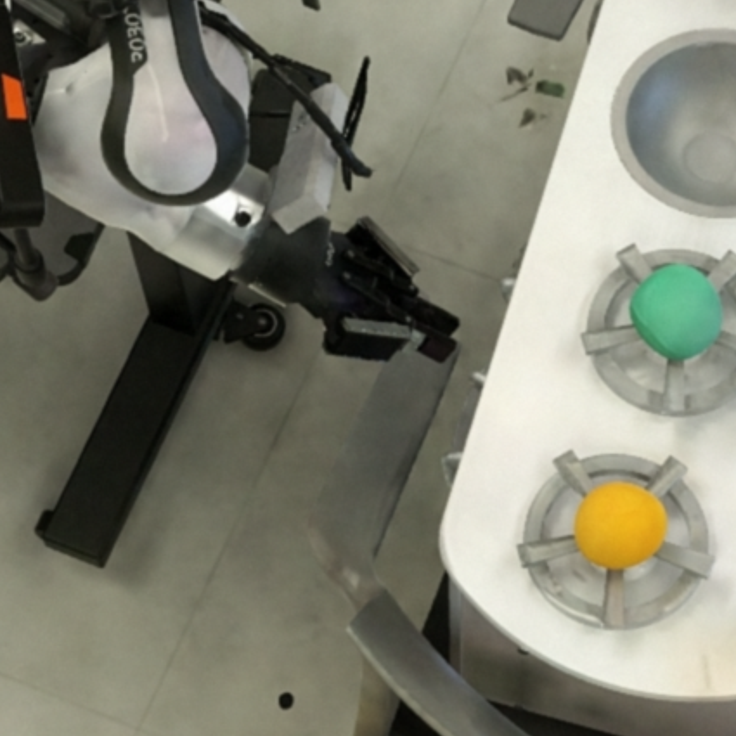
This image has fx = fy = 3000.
The distance from the camera to the green ball located at (671, 321) is 2.14 meters.
From the camera's viewpoint, the closer of the point at (677, 293) and the point at (38, 324) is the point at (677, 293).
The point at (445, 305) is at a depth of 3.20 meters.
The yellow ovoid located at (612, 530) has a depth from the camera of 2.07 meters.
Measured from the camera, the farther of the point at (584, 511) and the point at (296, 473) is the point at (296, 473).
The camera is separated from the point at (484, 636) by 2.36 meters.
The point at (400, 104) is at a depth of 3.31 meters.
